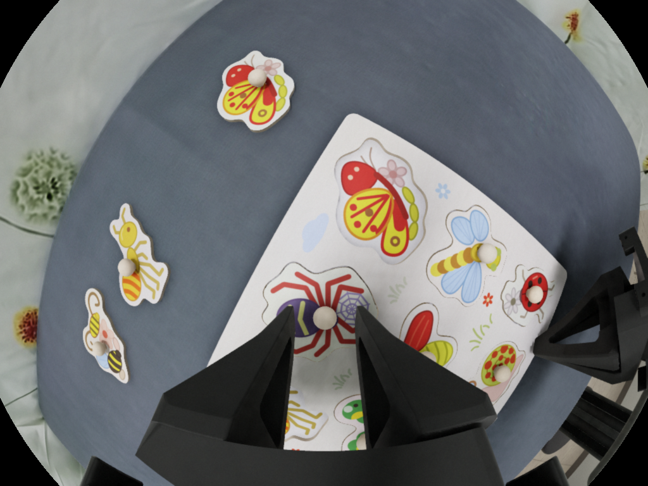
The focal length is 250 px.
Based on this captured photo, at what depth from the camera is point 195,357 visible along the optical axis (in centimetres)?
14.1

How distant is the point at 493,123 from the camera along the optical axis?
14.5cm

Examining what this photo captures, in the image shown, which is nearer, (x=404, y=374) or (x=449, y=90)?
(x=404, y=374)

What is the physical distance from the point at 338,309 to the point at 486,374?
0.405ft

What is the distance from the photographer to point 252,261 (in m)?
0.14

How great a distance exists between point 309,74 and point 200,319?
7.17 inches

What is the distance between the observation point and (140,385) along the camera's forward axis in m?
0.14

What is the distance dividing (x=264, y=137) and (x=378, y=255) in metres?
0.10

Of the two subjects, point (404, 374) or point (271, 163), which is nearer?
point (404, 374)

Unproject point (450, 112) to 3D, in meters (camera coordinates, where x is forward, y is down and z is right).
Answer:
(0.145, -0.094, 0.091)

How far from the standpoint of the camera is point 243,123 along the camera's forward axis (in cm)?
14.5

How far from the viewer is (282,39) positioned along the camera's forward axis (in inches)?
5.76

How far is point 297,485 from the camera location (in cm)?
2.7

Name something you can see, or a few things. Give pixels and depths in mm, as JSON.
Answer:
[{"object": "insect knob puzzle board", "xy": [388, 193], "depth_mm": 140}]

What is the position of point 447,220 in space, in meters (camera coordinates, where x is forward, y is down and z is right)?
(0.136, -0.014, 0.074)

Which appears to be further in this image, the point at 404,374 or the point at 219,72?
the point at 219,72

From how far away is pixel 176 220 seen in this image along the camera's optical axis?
14.3cm

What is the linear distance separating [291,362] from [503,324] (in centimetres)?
14.4
